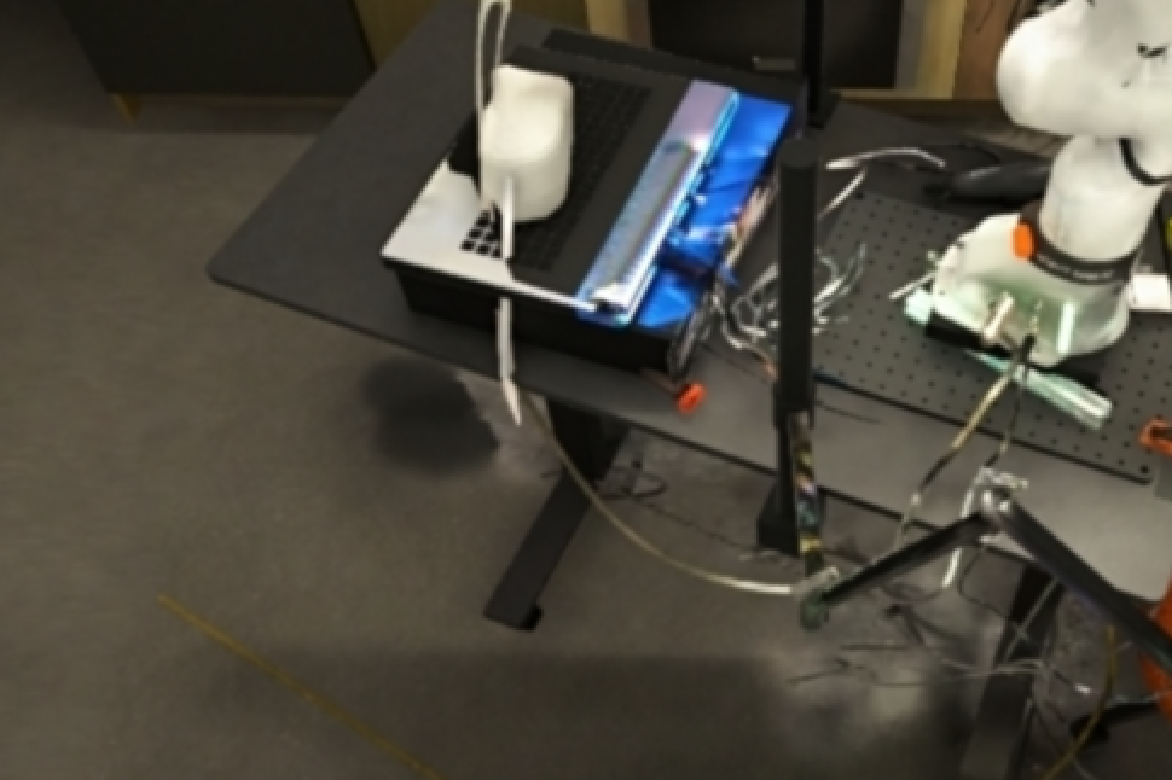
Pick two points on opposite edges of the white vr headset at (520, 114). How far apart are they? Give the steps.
True span ≈ 10.7 cm
Opposite edges: (478, 114), (572, 114)
Apparent span = 572 - 478 = 94 px
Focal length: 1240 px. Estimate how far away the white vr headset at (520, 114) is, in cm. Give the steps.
Depth = focal length × true span / apparent span = 1240 × 10.7 / 94 = 141.1 cm
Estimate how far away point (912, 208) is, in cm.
158.8
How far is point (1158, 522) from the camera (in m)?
1.342
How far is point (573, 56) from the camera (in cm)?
158.3
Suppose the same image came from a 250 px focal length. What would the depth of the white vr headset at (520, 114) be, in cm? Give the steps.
Depth = focal length × true span / apparent span = 250 × 10.7 / 94 = 28.5 cm
